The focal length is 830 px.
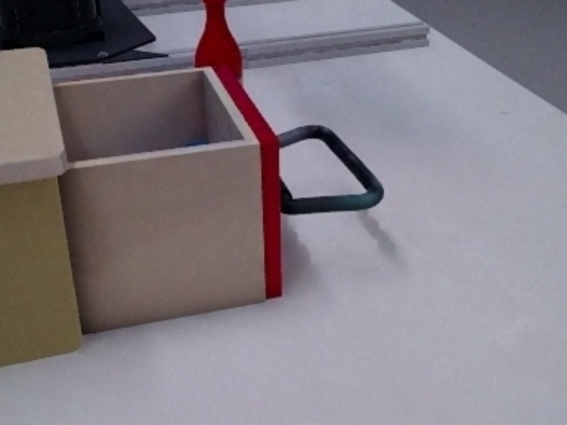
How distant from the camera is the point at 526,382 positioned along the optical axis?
0.36 metres

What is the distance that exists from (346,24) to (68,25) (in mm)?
291

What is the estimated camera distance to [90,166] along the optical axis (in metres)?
0.36

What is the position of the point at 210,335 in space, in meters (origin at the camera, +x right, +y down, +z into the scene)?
(-0.035, 0.059, 0.400)

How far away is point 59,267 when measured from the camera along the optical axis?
368 mm

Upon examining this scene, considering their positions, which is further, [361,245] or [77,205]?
[361,245]

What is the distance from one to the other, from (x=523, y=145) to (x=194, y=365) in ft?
1.04

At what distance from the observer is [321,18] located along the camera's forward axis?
0.88 metres

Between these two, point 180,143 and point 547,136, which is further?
point 547,136

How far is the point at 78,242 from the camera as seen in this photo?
378 millimetres

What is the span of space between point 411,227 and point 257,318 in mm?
124

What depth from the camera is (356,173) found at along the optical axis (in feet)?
1.47

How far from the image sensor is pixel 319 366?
377 mm

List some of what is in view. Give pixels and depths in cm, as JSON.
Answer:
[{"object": "drawer", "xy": [225, 198], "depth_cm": 38.8}]

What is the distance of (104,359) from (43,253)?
6.0 cm

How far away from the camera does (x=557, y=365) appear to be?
0.37 metres

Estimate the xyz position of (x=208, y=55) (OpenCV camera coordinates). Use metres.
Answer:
(-0.049, -0.104, 0.550)

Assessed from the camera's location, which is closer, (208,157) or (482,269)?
(208,157)
